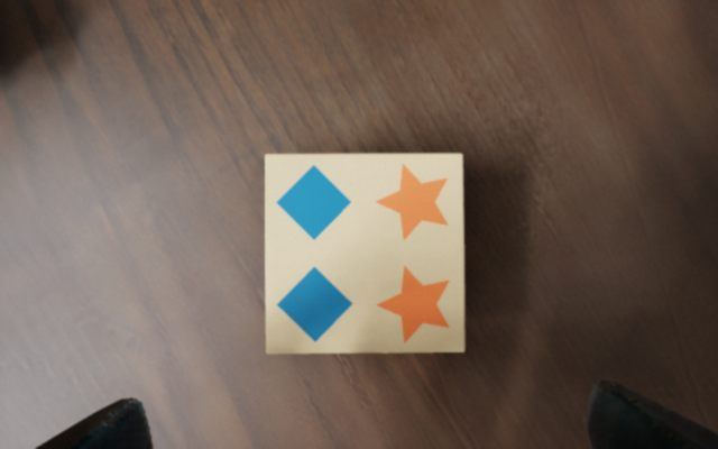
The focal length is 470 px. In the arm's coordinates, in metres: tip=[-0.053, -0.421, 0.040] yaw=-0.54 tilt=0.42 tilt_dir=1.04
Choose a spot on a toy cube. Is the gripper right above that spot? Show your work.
Toy cube: pixel (398, 267)
Where the gripper would land: (363, 335)
Error right in the picture ≈ 0.008 m
Error up in the picture ≈ 0.027 m
Picture right, in the arm's axes = (cos(yaw), sin(yaw)) = (cos(-0.54), sin(-0.54)) = (0.858, -0.514)
Picture up, in the arm's axes = (-sin(yaw), cos(yaw)) = (0.514, 0.858)
Move = error right × picture right + error up × picture up = 0.008 × (0.858, -0.514) + 0.027 × (0.514, 0.858) = (0.021, 0.019) m
Goal = tip + move = (-0.053, -0.421) + (0.021, 0.019) = (-0.032, -0.402) m
Distance to move = √(0.021² + 0.019²) = 0.028 m
Lined up (within 0.02 m)? 0.028 ≥ 0.02, so no
